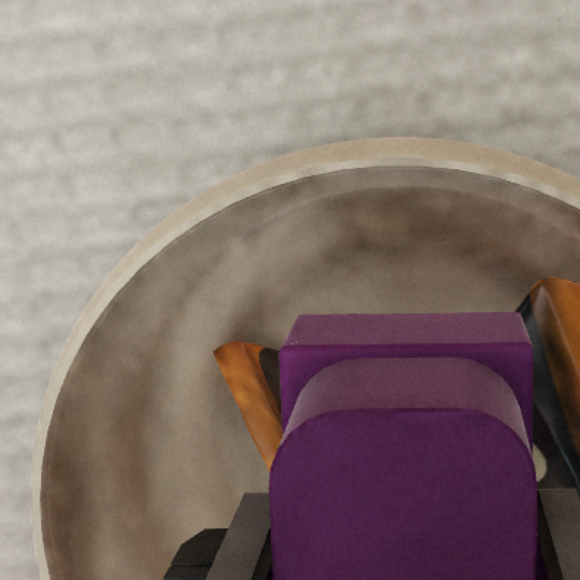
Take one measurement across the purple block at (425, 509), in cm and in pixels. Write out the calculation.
Physical span ≈ 2.8 cm
Edges: (269, 509), (536, 509)
Span in pixels = 536 - 269 = 267 px
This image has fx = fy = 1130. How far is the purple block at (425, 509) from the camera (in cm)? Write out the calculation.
Depth = focal length × physical span / span in pixels = 1130 × 2.8 / 267 = 11.9 cm
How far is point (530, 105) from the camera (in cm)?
21.0
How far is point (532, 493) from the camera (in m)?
0.118
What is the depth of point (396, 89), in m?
0.210
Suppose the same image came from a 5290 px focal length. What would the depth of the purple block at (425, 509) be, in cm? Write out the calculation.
Depth = focal length × physical span / span in pixels = 5290 × 2.8 / 267 = 55.5 cm
